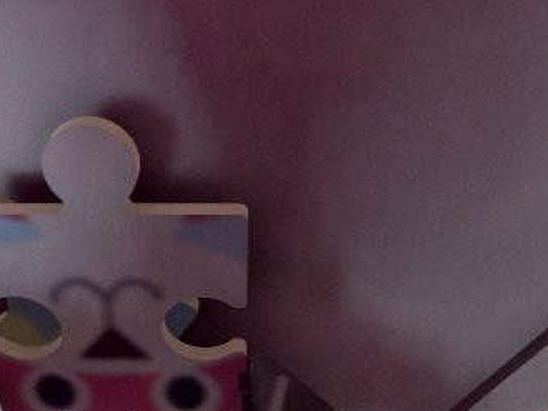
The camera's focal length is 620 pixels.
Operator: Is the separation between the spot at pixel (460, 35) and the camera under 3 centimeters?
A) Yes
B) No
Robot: B) No
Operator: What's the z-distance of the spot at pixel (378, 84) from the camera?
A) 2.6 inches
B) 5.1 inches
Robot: A) 2.6 inches
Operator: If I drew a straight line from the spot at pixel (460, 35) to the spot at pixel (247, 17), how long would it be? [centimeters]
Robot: 2.1 centimeters
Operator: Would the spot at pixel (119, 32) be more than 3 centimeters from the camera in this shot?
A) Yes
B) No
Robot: A) Yes
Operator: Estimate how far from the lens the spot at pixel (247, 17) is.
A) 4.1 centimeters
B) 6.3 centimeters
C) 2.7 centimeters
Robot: B) 6.3 centimeters
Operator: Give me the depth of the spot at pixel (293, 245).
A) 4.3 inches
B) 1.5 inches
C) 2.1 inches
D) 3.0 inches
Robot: D) 3.0 inches
